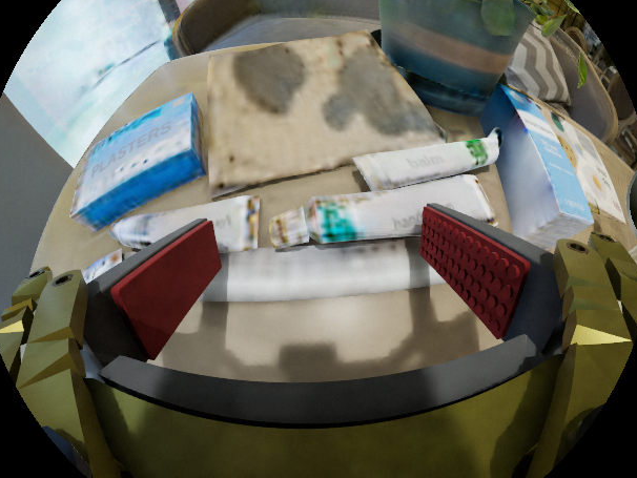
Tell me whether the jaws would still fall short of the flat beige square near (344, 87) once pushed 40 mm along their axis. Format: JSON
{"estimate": true}
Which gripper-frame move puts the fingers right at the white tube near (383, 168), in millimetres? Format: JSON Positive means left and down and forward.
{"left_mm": -34, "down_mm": -26, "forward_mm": 20}
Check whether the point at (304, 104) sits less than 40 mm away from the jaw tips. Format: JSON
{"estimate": false}
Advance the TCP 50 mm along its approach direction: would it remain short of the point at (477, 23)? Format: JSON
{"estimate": false}
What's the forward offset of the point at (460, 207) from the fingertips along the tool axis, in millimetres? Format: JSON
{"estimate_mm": 6}
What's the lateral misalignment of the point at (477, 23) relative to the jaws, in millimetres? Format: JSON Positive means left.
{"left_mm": -109}
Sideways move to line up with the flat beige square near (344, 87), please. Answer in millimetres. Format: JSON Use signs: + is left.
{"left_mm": -18}
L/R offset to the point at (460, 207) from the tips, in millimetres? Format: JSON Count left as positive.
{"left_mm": -76}
